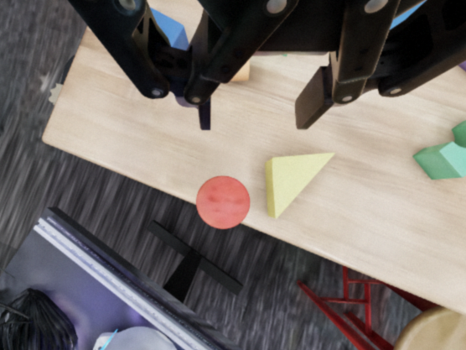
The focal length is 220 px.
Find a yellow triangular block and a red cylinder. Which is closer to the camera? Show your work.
Yellow triangular block: pixel (304, 169), depth ≈ 26.2 cm
Red cylinder: pixel (214, 201), depth ≈ 15.6 cm
Depths: 15.6 < 26.2
Closer to the camera: red cylinder
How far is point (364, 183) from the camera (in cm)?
29.1
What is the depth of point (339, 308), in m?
1.20
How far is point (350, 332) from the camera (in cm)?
75.4
